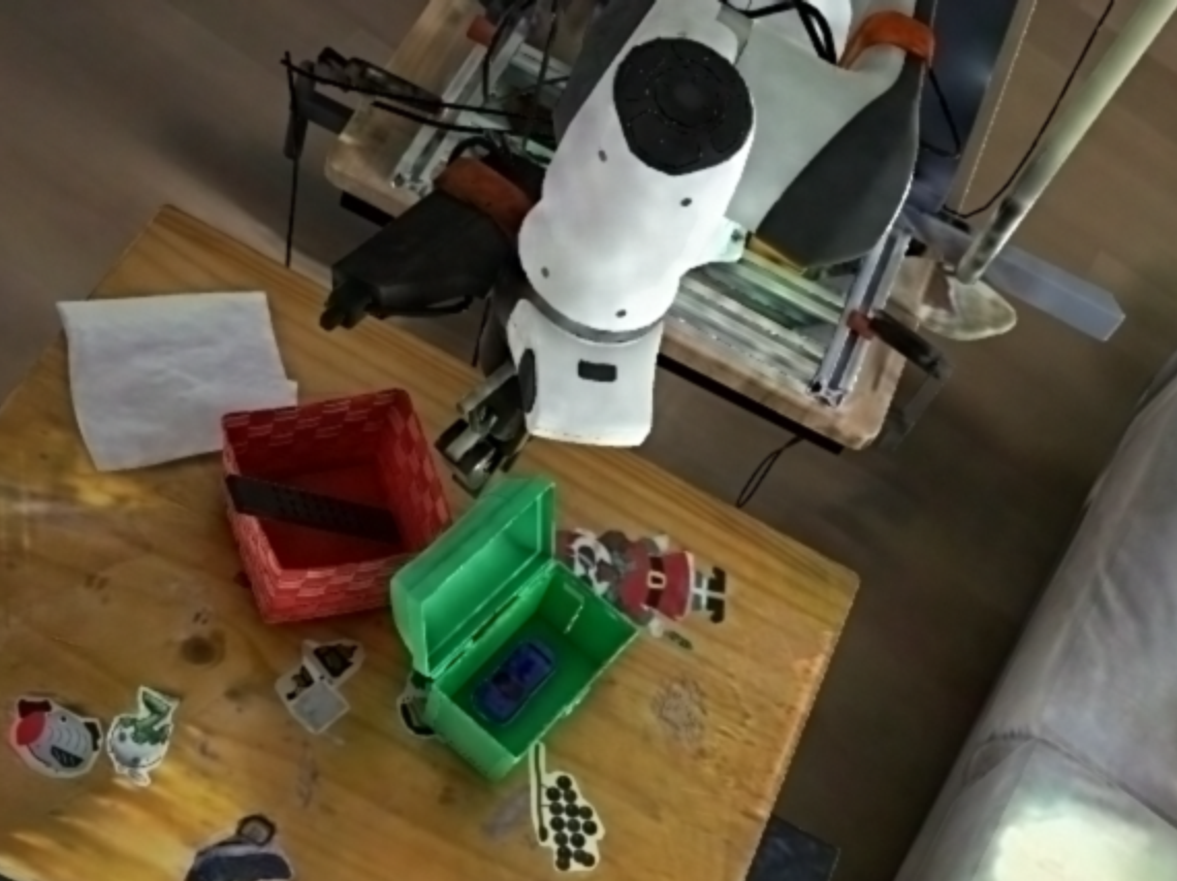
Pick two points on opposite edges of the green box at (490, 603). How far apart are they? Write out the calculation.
Physical size: about 14.9 cm
Edges: (434, 540), (577, 702)
Size in pixels = sqrt((577 - 434)^2 + (702 - 540)^2) = 216 px
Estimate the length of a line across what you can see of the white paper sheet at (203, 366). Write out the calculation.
Physical size: about 14.9 cm
Edges: (70, 389), (278, 354)
Size in pixels = sqrt((278 - 70)^2 + (389 - 354)^2) = 211 px
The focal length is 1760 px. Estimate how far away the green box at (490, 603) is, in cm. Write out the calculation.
Depth = focal length * physical size / size in pixels = 1760 * 14.9 / 216 = 121.4 cm
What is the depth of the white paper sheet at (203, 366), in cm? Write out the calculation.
Depth = focal length * physical size / size in pixels = 1760 * 14.9 / 211 = 124.3 cm
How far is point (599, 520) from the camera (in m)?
1.32
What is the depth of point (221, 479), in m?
1.21
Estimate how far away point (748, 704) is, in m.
1.29
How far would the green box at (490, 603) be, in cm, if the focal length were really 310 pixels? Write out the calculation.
Depth = focal length * physical size / size in pixels = 310 * 14.9 / 216 = 21.4 cm
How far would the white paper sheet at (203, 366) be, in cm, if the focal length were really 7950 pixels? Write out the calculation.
Depth = focal length * physical size / size in pixels = 7950 * 14.9 / 211 = 561.4 cm
